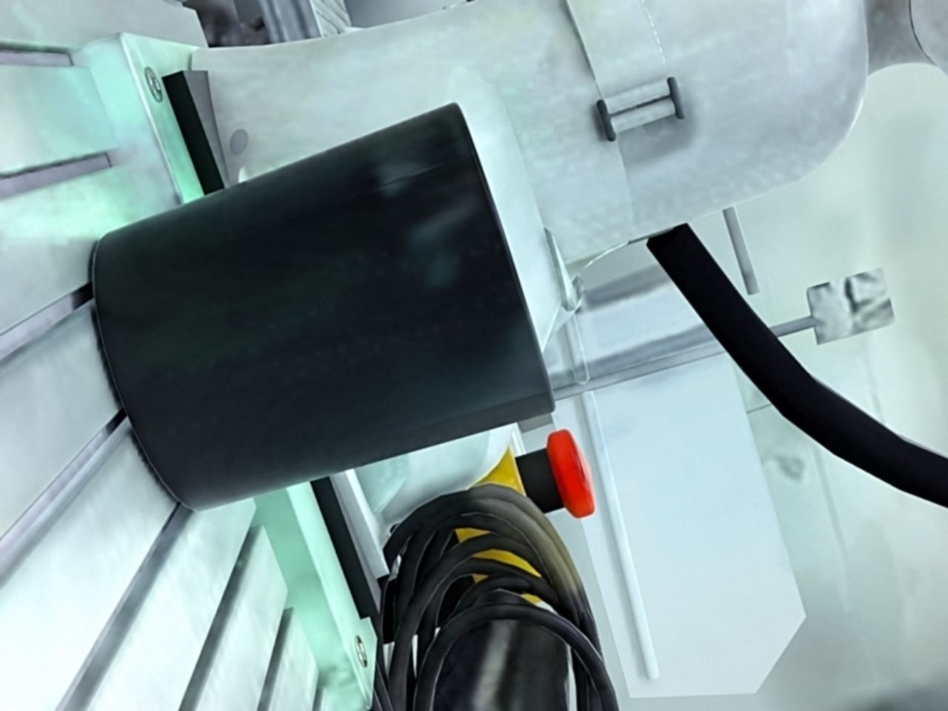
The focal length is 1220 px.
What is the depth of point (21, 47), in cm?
32.0
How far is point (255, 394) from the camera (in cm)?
29.5
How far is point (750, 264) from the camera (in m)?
2.04
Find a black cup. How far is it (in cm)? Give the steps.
Position in the image: (338, 330)
Edge pixels: (114, 383), (511, 254)
Size in the image = √((511 − 114)² + (383 − 254)²) = 417 px
Actual size ≈ 10.0 cm
Depth = focal length × actual size ÷ size in the image = 1220 × 10.0 ÷ 417 = 29.3 cm
